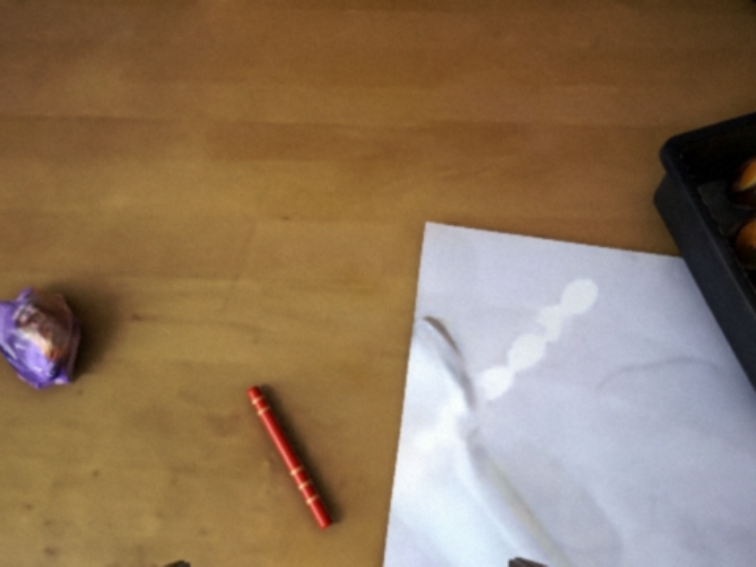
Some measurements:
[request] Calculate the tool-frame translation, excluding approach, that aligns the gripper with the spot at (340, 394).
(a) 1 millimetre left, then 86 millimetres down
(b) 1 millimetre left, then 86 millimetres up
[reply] a
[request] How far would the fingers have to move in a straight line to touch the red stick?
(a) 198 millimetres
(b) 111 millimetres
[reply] a
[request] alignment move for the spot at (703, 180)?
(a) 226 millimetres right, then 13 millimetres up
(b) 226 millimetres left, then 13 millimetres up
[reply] a
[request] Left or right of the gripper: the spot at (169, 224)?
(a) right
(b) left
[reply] b
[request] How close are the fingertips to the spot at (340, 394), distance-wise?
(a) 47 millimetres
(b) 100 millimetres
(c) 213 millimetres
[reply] c
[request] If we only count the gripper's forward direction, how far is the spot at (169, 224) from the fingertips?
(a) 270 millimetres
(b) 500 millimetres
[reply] a
